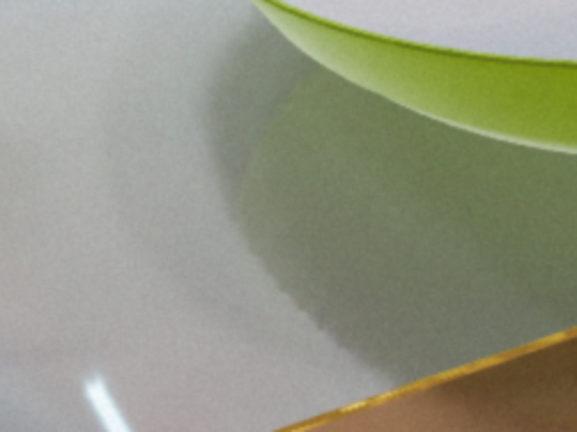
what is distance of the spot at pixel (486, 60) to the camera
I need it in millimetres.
That's 239 millimetres.
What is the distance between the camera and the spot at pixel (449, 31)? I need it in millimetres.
Its depth is about 354 millimetres.
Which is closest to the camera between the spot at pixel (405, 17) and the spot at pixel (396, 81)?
That's the spot at pixel (396, 81).
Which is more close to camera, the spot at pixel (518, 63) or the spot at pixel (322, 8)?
The spot at pixel (518, 63) is closer.
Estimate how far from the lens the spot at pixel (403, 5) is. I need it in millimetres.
384 millimetres.
